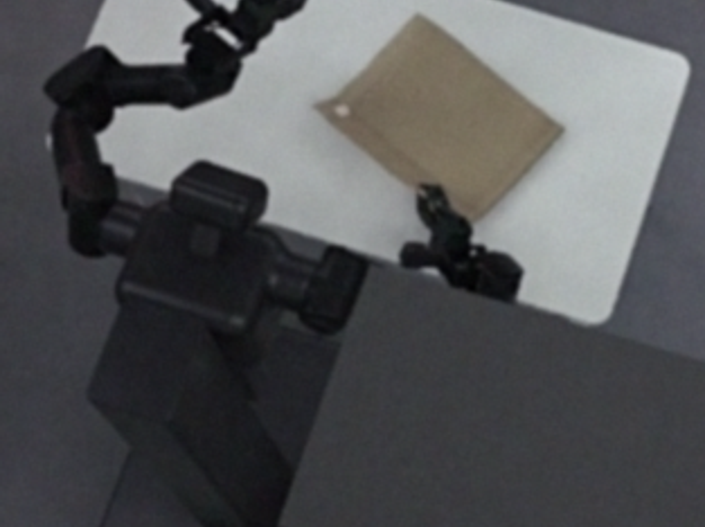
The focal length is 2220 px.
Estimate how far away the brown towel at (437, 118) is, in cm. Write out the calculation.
True span ≈ 40.2 cm
Opposite edges: (369, 62), (516, 182)
Span in pixels = √((516 - 369)² + (182 - 62)²) = 190 px
Depth = focal length · true span / span in pixels = 2220 · 40.2 / 190 = 469.7 cm
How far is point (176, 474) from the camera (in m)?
4.08
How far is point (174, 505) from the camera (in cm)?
473.0
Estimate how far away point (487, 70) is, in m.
4.52
